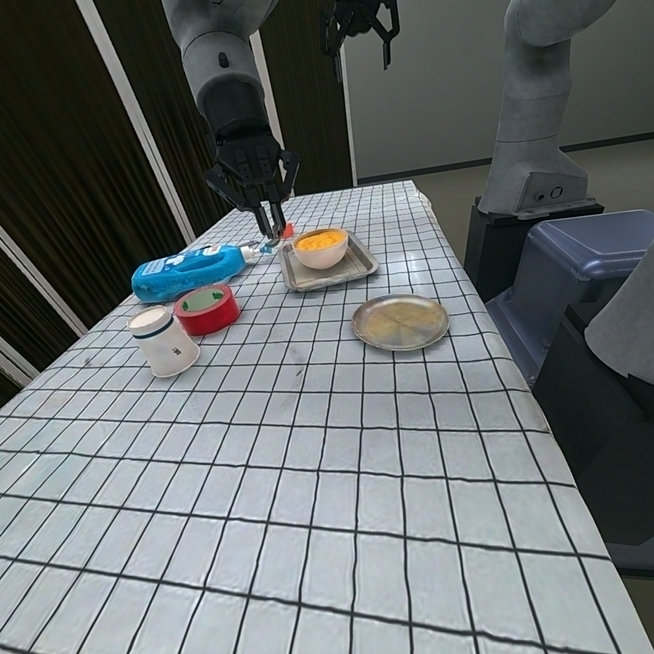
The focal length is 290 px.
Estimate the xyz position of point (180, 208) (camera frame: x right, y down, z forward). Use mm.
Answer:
(-555, -449, 1088)

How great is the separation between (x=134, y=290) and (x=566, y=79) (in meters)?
0.896

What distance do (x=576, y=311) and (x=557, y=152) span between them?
1.384ft

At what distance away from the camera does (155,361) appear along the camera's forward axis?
15.76 inches

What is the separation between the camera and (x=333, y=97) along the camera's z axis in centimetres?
122.8

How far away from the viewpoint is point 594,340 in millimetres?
316

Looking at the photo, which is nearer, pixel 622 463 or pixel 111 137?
pixel 622 463

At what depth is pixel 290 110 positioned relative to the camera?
47.09 inches

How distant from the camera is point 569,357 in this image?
35.9 cm

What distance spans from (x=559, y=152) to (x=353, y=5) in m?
0.480

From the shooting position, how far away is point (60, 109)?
0.818 m

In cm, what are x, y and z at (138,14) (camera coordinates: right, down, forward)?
(-54.1, -89.9, 82.6)

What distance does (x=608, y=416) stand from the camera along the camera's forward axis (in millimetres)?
296

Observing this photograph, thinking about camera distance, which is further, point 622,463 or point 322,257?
point 322,257

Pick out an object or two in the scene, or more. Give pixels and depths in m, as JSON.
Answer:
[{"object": "red tape roll", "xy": [205, 301], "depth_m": 0.531}, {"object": "white paper cup", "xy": [162, 357], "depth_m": 0.398}, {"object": "round metal dish", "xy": [411, 317], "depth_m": 0.425}, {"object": "blue pump bottle", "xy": [181, 270], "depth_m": 0.592}]

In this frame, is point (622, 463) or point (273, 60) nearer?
point (622, 463)

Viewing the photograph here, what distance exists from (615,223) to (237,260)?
69.8 centimetres

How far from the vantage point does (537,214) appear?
0.605 meters
